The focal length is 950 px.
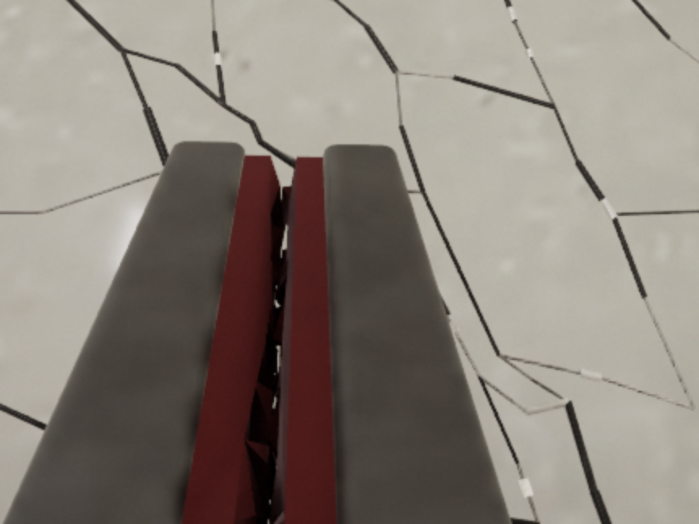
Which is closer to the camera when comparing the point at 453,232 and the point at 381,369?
the point at 381,369

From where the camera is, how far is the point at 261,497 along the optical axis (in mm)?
43

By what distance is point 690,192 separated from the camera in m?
0.170

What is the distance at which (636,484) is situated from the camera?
150mm

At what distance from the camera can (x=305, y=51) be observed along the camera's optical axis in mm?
175

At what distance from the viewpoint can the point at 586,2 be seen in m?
0.184

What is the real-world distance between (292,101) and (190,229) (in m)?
0.117

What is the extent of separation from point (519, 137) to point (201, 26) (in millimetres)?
63

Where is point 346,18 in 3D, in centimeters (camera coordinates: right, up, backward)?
(-0.1, 4.7, -17.9)

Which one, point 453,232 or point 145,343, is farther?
point 453,232

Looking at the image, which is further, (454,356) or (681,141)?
(681,141)

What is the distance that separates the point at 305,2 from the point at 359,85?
21 millimetres

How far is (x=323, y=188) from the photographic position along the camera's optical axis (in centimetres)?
6.5

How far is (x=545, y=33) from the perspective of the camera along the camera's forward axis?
181mm

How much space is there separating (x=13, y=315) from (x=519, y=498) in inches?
3.34

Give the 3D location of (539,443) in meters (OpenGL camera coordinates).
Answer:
(0.029, -0.028, -0.152)

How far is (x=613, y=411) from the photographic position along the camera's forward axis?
15.4 cm

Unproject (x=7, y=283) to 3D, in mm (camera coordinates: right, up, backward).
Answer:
(-56, -3, -155)

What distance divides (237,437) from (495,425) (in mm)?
115

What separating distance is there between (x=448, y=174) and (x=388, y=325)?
12.2 centimetres

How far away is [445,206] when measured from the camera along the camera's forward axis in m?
0.166
